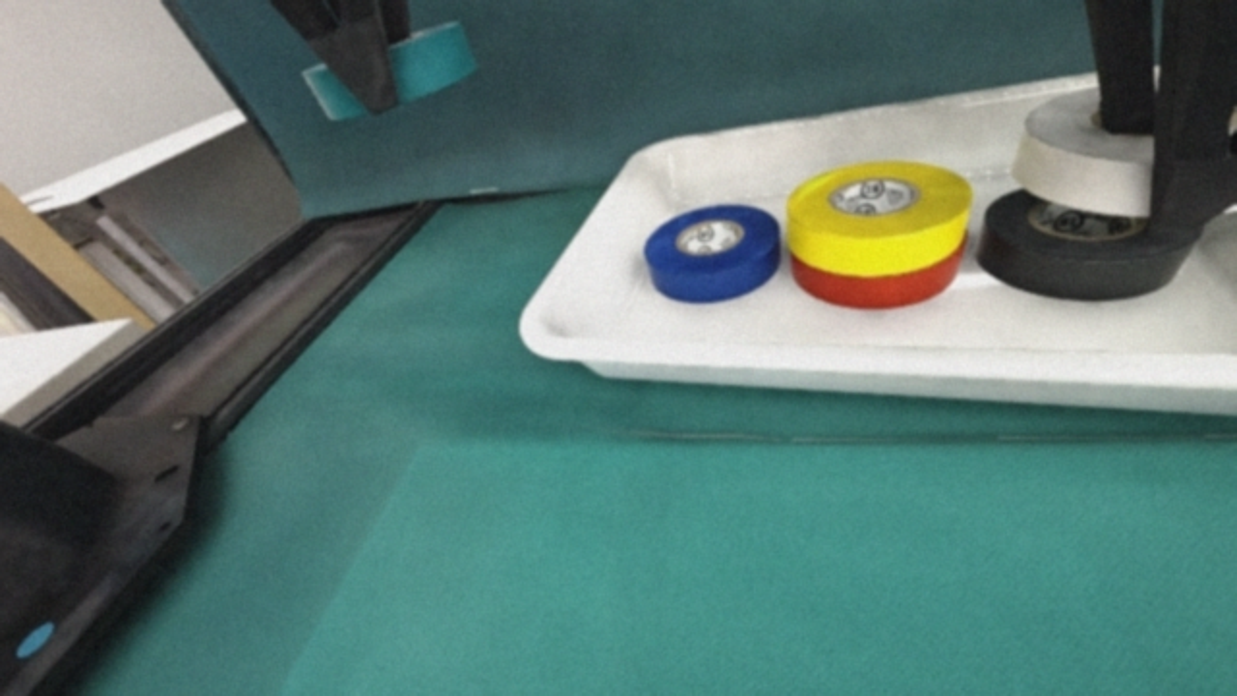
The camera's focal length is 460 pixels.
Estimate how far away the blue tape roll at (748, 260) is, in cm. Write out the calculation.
Actual size ≈ 7.4 cm
Opposite edges: (644, 254), (780, 254)
Size in pixels = 780 − 644 = 136 px
Depth = focal length × actual size ÷ size in pixels = 460 × 7.4 ÷ 136 = 25.0 cm
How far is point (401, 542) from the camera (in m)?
0.169
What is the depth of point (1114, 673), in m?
0.099
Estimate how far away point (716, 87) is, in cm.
35.7
